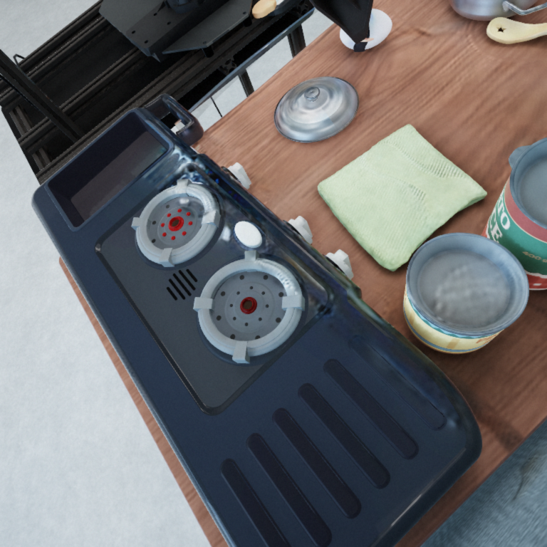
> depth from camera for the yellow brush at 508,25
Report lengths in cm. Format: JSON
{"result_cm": 35.6}
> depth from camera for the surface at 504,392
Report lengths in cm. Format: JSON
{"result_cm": 24.2}
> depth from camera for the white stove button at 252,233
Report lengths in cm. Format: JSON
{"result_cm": 29.5}
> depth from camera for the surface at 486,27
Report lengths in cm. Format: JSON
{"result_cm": 36.9}
